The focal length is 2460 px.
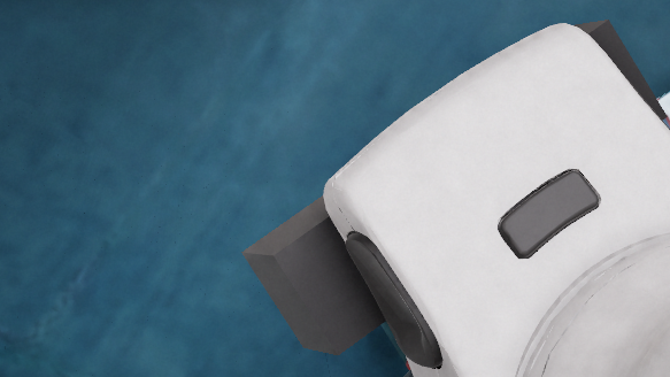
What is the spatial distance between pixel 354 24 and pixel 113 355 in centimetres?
12.8

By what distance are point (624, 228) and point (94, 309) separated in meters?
0.286

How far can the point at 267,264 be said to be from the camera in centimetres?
51.4

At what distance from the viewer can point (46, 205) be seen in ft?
2.467

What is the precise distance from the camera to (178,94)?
2.502 ft

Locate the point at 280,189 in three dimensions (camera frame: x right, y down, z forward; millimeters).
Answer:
(-17, 0, 756)

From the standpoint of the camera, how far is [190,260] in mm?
749

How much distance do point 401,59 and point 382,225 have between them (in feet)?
0.942

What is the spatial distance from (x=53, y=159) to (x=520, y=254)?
297 mm

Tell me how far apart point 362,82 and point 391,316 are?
0.269 m

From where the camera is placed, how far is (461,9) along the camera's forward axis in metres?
0.773

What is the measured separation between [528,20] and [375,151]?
28.9 centimetres

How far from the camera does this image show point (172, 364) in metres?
0.740

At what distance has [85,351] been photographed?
2.430ft

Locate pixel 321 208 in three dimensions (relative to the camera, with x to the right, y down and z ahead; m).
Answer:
(-0.003, 0.004, 0.521)

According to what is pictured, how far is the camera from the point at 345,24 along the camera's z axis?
0.770 meters

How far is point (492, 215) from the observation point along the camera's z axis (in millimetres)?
488

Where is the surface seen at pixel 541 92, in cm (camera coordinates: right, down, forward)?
(4.2, -1.9, 49.5)
